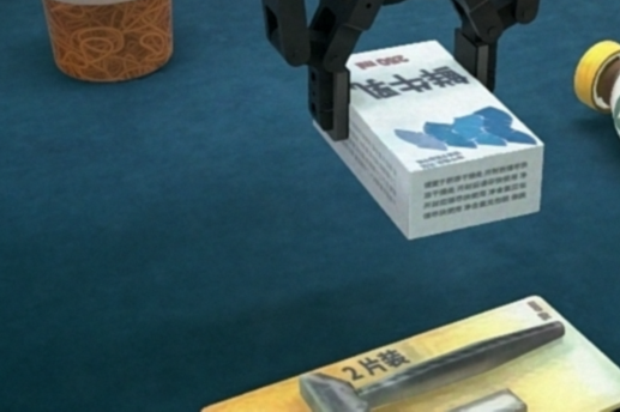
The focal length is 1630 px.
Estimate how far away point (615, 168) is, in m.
0.94
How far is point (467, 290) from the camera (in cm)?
83.8
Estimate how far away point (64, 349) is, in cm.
80.2
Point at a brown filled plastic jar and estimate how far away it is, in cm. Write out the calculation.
Pixel: (124, 35)
Opposite edges: (50, 40), (172, 27)
Size in pixels = √((172 - 50)² + (40 - 27)²) = 123 px
Actual size ≈ 7.9 cm
Distance = focal length · actual size / size in pixels = 1630 · 7.9 / 123 = 104.7 cm
